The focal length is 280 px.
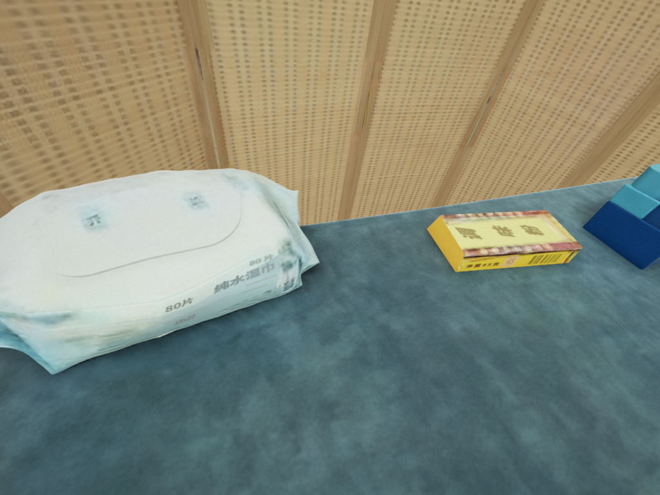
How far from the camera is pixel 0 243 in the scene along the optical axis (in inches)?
6.84

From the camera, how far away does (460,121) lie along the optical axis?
1075 mm

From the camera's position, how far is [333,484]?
0.139m

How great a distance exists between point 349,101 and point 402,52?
0.663 feet

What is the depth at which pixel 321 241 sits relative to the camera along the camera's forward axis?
0.257 metres

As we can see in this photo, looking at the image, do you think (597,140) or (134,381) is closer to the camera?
(134,381)

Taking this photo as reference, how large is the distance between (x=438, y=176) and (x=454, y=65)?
1.502 ft

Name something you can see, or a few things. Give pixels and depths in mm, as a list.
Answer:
- yellow box (460,247): 239 mm
- dark blue long block (620,238): 282 mm
- light blue block (637,192): 264 mm

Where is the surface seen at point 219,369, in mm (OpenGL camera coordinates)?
(-68, -75, -171)

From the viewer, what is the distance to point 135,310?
0.150 meters

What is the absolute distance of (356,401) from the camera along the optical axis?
166 mm

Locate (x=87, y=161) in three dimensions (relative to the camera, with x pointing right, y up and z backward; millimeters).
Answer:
(-442, 157, -509)

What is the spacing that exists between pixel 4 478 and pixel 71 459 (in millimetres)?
26

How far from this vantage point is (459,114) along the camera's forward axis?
1049 mm

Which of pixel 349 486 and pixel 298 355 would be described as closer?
pixel 349 486

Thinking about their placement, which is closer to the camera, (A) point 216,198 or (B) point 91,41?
(A) point 216,198

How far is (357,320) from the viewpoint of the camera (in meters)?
0.204

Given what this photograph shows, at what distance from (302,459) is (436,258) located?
0.187 metres
